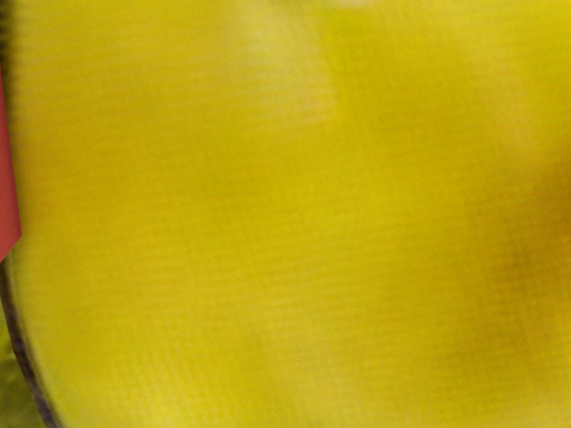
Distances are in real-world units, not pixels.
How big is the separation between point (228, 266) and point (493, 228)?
2.8 centimetres

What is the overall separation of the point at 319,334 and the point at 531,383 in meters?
0.02

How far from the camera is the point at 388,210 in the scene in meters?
0.09

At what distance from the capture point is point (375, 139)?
0.09 meters

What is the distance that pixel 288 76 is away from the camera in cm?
8.6

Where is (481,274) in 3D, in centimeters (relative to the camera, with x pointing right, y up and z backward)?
(2.1, -0.6, -9.3)

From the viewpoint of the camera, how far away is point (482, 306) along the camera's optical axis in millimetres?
95

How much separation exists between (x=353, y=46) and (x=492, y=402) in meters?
0.04

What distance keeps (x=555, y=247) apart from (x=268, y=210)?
30 mm

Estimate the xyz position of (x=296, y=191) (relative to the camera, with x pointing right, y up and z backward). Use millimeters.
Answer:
(1, 2, -91)

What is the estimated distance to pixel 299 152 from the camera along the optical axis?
0.292 feet

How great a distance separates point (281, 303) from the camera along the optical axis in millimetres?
96

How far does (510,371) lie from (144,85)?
5.0cm

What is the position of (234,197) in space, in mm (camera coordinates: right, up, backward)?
(-5, 2, -92)

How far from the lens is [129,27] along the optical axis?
0.09 metres

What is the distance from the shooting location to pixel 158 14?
8.4cm

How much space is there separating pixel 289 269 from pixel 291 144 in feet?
0.05

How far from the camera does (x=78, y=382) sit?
0.10m
